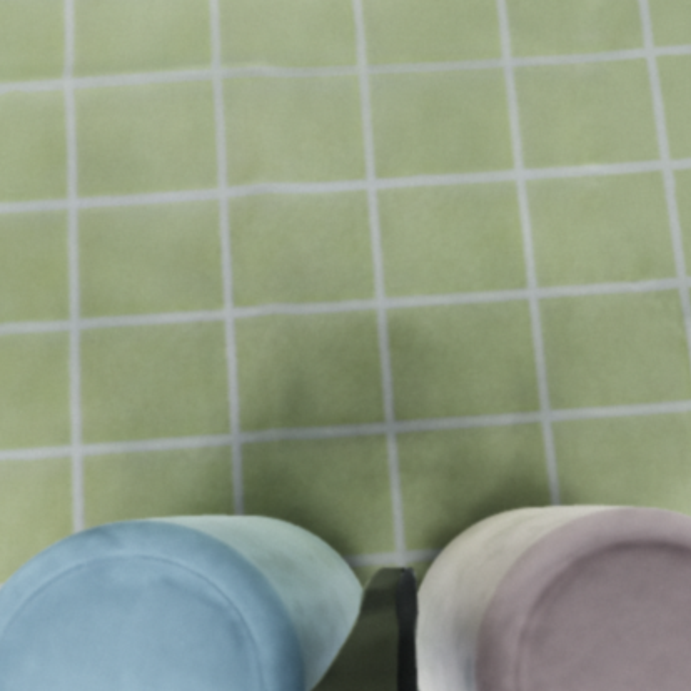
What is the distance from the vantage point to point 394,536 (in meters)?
0.18

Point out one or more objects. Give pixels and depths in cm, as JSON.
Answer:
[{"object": "pink cup", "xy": [581, 683], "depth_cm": 9.3}]

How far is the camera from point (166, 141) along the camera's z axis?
236 mm

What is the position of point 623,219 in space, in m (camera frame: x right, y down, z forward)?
(0.090, -0.036, 0.214)

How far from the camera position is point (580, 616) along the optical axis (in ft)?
0.32

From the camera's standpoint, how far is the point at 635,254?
21.0 centimetres

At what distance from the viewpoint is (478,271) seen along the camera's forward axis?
212 mm

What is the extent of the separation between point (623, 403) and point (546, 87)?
0.11 metres

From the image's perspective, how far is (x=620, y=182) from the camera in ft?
0.72

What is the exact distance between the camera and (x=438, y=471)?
189 mm

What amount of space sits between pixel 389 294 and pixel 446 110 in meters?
0.07

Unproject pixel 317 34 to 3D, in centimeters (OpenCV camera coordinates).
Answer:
(-0.6, -9.5, 24.6)

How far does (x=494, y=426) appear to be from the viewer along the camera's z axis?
194 mm
